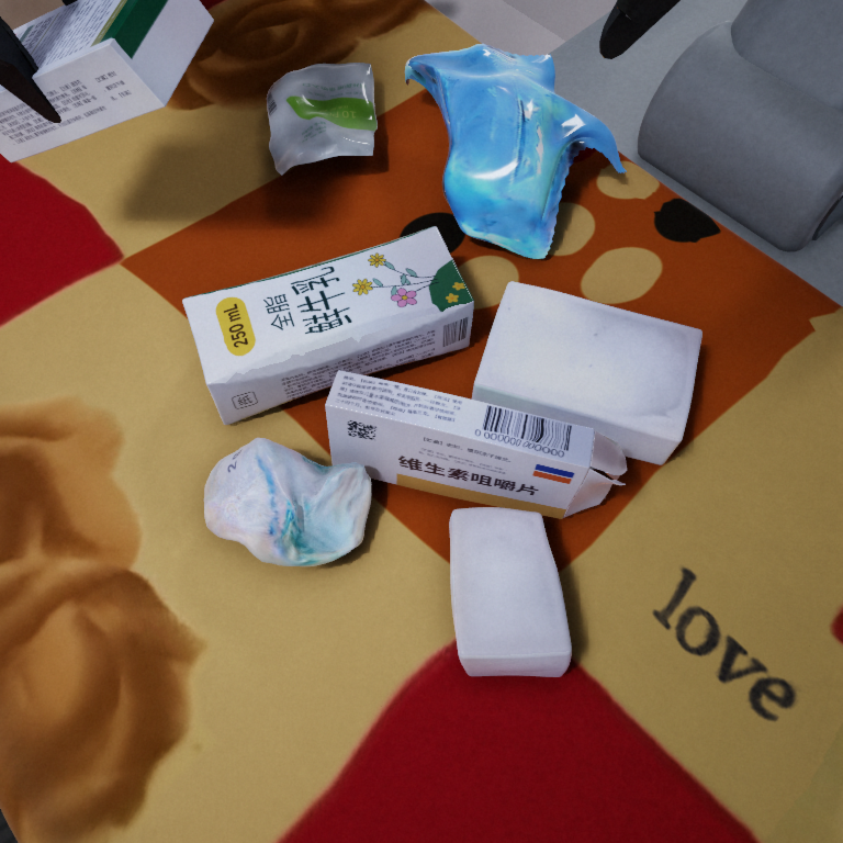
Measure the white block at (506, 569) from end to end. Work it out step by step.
Real size ~ 6.3 cm
Opposite edges: (502, 508), (515, 674)
Apparent size = sqrt((515 - 502)**2 + (674 - 508)**2) = 167 px
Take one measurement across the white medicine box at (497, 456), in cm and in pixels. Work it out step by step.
Real size ~ 11.9 cm
Opposite edges: (327, 417), (620, 485)
Apparent size = sqrt((620 - 327)**2 + (485 - 417)**2) = 301 px
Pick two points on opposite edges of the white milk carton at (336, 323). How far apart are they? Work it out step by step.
Real size ~ 12.2 cm
Opposite edges: (201, 363), (466, 285)
Apparent size = sqrt((466 - 201)**2 + (363 - 285)**2) = 276 px
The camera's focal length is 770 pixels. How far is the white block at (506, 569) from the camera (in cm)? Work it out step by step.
Depth = focal length * real size / apparent size = 770 * 6.3 / 167 = 29.0 cm
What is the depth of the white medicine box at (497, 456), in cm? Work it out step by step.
Depth = focal length * real size / apparent size = 770 * 11.9 / 301 = 30.4 cm
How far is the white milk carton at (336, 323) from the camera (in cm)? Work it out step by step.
Depth = focal length * real size / apparent size = 770 * 12.2 / 276 = 34.0 cm
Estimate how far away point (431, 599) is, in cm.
31.9
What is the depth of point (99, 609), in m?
0.321
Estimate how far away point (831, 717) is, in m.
0.295
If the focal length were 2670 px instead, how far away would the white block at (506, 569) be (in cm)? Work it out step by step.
Depth = focal length * real size / apparent size = 2670 * 6.3 / 167 = 100.7 cm
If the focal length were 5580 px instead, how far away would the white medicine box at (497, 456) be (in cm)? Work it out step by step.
Depth = focal length * real size / apparent size = 5580 * 11.9 / 301 = 220.6 cm
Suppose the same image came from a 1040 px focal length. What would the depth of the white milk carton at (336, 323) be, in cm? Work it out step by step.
Depth = focal length * real size / apparent size = 1040 * 12.2 / 276 = 46.0 cm
